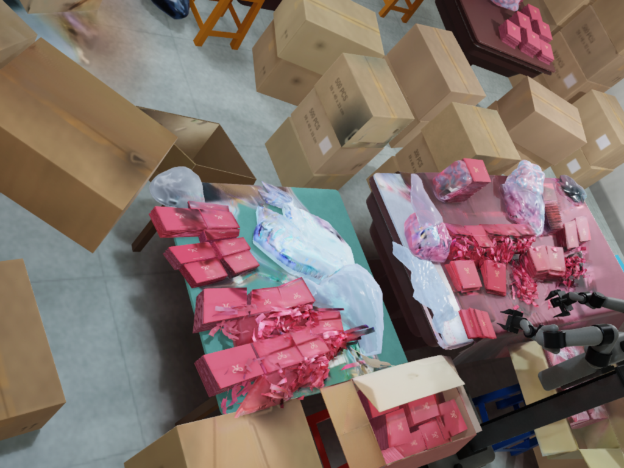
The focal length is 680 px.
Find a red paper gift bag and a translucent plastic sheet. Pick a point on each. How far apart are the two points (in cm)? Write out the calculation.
Red paper gift bag: at (481, 314), depth: about 327.7 cm
Translucent plastic sheet: at (423, 273), depth: about 322.2 cm
Difference in the image plane: about 35.1 cm
Depth difference = 327.7 - 322.2 = 5.5 cm
Total distance = sqrt(difference in the image plane^2 + depth difference^2) = sqrt(35.1^2 + 5.5^2) = 35.5 cm
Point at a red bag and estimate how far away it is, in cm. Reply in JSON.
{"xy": [332, 317], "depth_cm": 298.6}
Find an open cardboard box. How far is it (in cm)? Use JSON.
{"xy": [390, 387], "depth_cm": 284.2}
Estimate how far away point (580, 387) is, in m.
3.015
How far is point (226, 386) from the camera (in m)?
2.493
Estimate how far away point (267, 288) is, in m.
2.858
